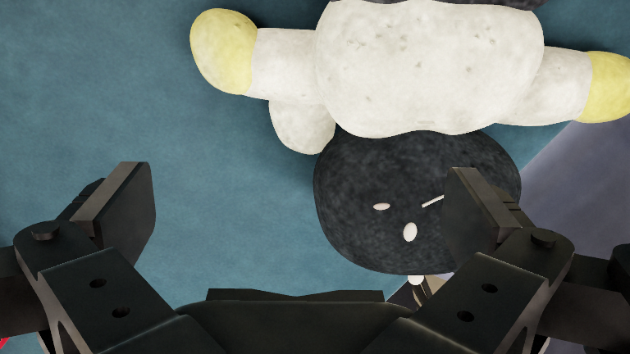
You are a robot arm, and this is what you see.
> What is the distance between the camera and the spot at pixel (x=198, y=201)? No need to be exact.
Approx. 10 inches
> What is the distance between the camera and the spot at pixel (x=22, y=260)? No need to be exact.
Approx. 4 inches
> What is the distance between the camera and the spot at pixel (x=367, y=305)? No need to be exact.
Approx. 3 inches
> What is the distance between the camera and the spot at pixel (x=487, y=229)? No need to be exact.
Approx. 4 inches
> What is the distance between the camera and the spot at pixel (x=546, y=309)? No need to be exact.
Approx. 4 inches
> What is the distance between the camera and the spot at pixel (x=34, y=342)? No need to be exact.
Approx. 13 inches
